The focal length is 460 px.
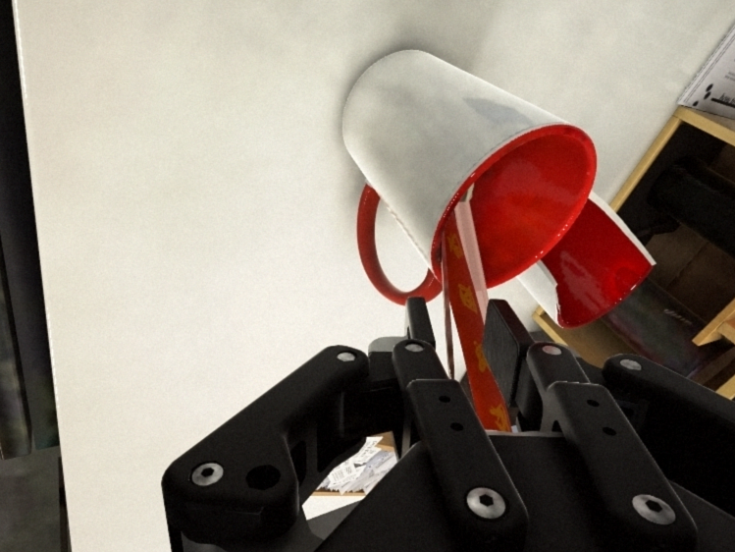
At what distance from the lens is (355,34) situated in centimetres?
23.9

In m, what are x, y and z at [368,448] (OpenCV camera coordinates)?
(0.001, 0.167, 0.448)

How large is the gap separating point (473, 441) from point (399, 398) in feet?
0.127

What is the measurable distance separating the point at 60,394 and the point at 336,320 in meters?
0.200

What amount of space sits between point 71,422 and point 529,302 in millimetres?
454

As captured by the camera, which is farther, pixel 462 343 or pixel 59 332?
pixel 59 332

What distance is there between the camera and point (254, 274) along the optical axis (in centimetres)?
31.6

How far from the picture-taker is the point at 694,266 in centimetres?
51.9

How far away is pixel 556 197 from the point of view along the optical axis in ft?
0.773

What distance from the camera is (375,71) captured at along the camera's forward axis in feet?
0.805

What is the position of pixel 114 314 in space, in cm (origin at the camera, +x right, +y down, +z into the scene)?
(-15.6, 2.4, 28.6)

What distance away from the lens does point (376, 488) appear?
0.083 metres

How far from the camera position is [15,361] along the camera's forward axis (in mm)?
336

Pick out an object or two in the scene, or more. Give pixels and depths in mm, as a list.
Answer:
- white mug [536,181]: 244 mm
- black cylinder [719,199]: 421 mm

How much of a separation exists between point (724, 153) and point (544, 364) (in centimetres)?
51.4

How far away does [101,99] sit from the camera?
0.677ft

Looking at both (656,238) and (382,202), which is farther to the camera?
(656,238)

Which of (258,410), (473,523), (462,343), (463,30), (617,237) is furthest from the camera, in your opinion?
(617,237)
